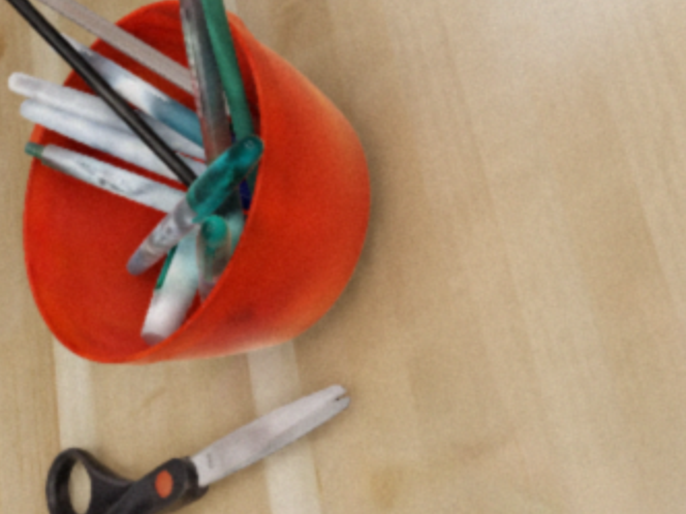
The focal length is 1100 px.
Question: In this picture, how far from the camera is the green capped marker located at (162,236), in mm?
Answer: 422mm

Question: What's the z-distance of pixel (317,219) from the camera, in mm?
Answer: 390mm

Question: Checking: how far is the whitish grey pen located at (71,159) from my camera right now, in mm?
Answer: 434mm

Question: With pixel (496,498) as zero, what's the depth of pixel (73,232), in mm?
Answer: 85mm

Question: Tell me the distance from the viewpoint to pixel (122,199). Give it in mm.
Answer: 479mm

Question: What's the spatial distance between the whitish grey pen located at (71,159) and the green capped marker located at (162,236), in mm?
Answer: 50mm

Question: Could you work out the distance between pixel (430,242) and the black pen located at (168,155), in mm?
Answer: 108mm

